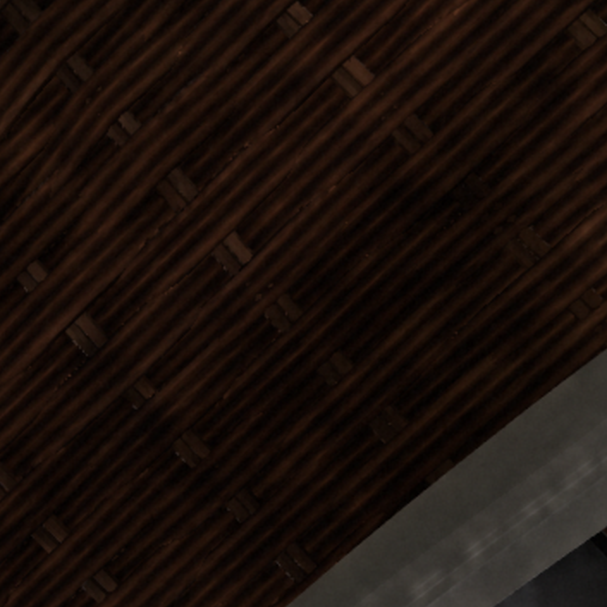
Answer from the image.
Question: Quick one: depth of the point at 537,506 (cm)?
Answer: ~7.0 centimetres

Question: Estimate the real-world distance between the point at 372,219 and the point at 121,9. Report lengths in cm.
Answer: ~4.6 centimetres

Question: How far is the point at 372,219 from where the picture was taken (cm)?
Answer: ~15.6 centimetres

Question: How far from the point at 236,98 is the point at 537,506 (cm)?
Answer: ~9.7 centimetres

